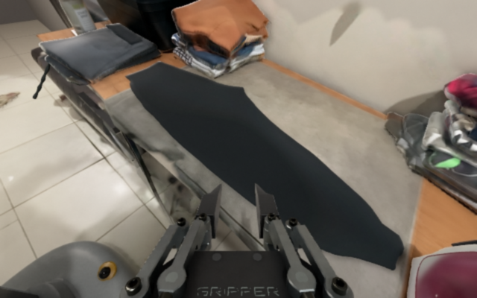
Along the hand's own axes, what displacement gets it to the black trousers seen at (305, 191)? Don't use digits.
right: one hundred fourteen millimetres, down: sixty-eight millimetres, forward: one hundred eleven millimetres
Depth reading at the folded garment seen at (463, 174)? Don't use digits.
three hundred one millimetres
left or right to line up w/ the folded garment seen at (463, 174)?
right
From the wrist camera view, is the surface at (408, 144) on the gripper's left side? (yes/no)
no
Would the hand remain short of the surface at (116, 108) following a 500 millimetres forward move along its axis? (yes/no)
no
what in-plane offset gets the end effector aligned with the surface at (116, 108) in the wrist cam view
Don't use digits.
left: two hundred sixty-eight millimetres, up: sixty millimetres
